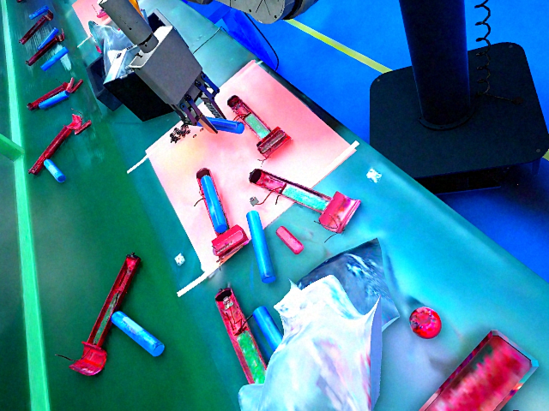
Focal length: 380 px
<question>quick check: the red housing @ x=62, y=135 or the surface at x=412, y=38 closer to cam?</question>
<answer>the surface at x=412, y=38</answer>
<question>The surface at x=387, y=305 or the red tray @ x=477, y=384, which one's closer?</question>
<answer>the red tray @ x=477, y=384</answer>
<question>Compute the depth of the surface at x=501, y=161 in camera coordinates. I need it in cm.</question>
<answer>113.6 centimeters</answer>
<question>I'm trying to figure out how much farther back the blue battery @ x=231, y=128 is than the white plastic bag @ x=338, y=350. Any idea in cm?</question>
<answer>31.3 centimeters</answer>
